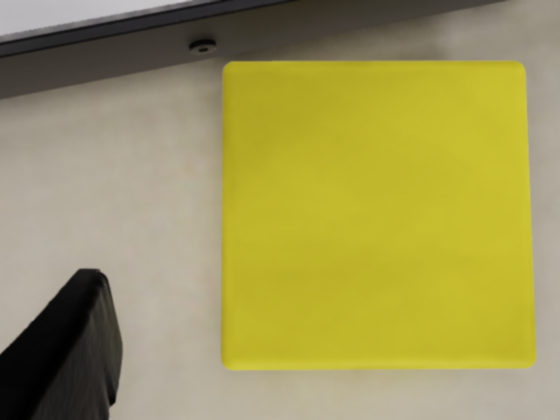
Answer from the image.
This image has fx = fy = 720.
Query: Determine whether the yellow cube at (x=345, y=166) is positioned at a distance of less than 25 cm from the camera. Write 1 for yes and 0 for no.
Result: 1
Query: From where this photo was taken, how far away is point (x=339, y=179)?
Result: Around 14.0 cm.
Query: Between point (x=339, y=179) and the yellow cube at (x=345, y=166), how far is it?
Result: Around 0.3 cm.
